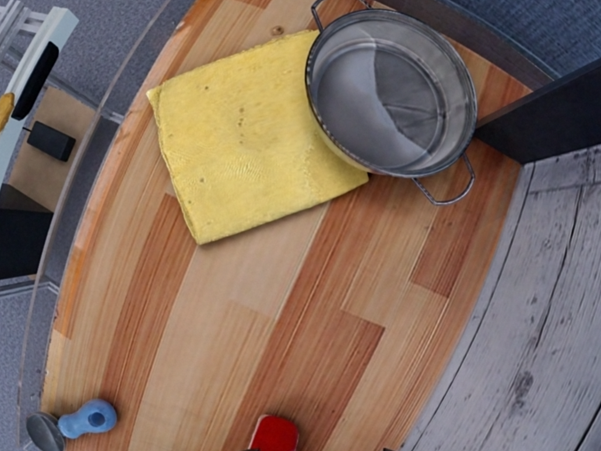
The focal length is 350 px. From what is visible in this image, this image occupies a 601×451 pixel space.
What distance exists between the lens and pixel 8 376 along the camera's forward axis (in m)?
0.768

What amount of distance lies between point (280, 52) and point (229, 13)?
5.2 cm

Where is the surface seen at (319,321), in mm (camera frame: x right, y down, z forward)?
(10, 55, 195)

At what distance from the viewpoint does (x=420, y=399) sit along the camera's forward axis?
19.4 centimetres

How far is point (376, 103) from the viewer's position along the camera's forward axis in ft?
0.634

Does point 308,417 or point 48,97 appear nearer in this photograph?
point 308,417

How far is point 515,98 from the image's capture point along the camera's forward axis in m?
0.201

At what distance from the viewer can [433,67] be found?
0.623 feet

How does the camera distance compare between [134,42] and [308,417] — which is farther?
[134,42]

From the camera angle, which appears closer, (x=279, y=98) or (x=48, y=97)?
(x=279, y=98)

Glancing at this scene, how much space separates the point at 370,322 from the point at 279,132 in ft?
0.398

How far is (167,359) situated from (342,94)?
0.190 metres

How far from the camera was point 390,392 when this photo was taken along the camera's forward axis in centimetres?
19.4

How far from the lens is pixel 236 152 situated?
18.8 centimetres

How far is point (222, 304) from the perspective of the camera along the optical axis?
0.636 feet

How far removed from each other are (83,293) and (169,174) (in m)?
0.096

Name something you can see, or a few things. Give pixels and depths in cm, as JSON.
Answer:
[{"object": "silver metal pot", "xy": [386, 59], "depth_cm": 19.5}, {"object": "blue-handled utensil", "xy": [50, 440], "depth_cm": 18.2}]

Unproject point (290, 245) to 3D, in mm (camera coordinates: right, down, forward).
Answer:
(-6, 11, 195)
